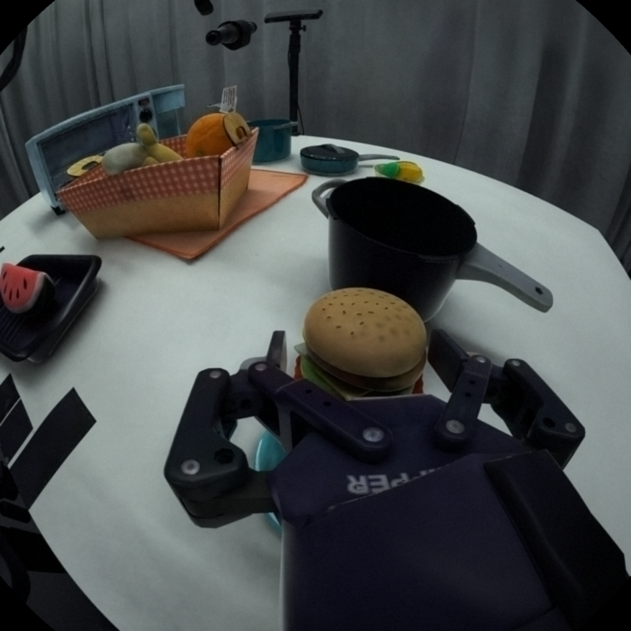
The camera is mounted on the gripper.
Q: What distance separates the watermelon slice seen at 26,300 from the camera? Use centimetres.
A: Around 19.0 cm
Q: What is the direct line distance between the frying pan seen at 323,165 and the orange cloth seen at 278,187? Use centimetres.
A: Around 9.6 cm
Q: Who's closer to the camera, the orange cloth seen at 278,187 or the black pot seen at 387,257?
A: The black pot
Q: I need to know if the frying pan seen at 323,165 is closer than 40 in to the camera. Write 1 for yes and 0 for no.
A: 1
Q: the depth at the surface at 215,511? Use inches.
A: Around 2.5 in
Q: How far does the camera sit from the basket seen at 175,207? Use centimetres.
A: Around 28.8 cm
